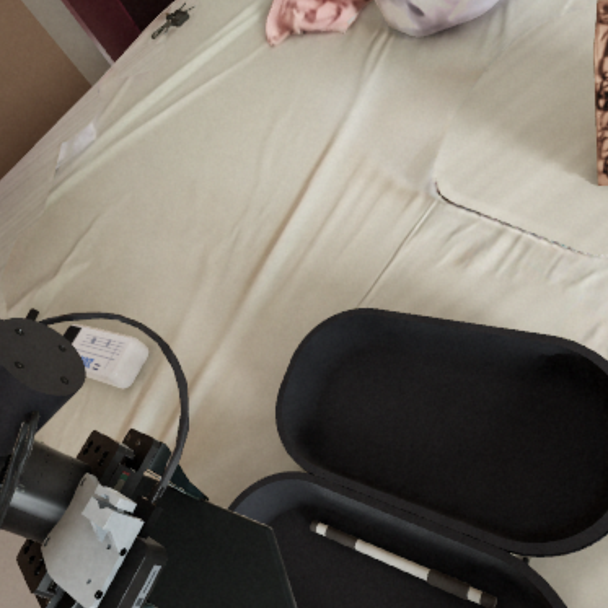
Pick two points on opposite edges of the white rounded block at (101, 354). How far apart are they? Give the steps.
True size ~ 7.2 cm
Opposite edges: (94, 379), (110, 330)
Size in the image = sqrt((110 - 94)**2 + (379 - 330)**2) = 52 px
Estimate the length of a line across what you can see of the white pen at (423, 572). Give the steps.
True size ~ 15.9 cm
Opposite edges: (311, 522), (495, 604)
Size in the image = sqrt((495 - 311)**2 + (604 - 522)**2) = 201 px
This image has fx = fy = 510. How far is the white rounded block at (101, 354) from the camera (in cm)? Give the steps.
Distance from the camera = focal length * true size / size in the image = 510 * 7.2 / 52 = 70.6 cm
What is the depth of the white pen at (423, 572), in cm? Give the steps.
Distance from the camera = focal length * true size / size in the image = 510 * 15.9 / 201 = 40.3 cm
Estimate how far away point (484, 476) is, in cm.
42.6
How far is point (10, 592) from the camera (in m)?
1.271
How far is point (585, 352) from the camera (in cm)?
38.8
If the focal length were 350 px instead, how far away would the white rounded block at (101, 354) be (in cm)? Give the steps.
Distance from the camera = focal length * true size / size in the image = 350 * 7.2 / 52 = 48.5 cm
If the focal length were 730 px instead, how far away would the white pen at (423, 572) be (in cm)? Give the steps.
Distance from the camera = focal length * true size / size in the image = 730 * 15.9 / 201 = 57.7 cm
